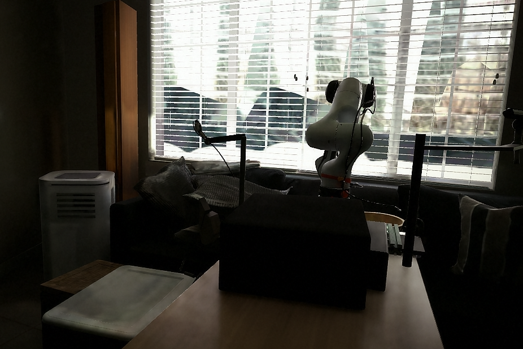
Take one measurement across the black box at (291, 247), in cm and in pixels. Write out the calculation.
Real size: about 44.2 cm
Edge pixels: (219, 240), (388, 257)
Apparent size = sqrt((388 - 219)^2 + (257 - 240)^2) = 170 px
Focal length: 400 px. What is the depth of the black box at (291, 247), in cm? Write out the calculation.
Distance from the camera = focal length * real size / apparent size = 400 * 44.2 / 170 = 104.0 cm
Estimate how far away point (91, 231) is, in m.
2.382
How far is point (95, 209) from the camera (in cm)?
236.5
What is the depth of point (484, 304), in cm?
165.5
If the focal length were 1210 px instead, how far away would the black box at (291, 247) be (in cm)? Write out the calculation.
Distance from the camera = focal length * real size / apparent size = 1210 * 44.2 / 170 = 314.6 cm
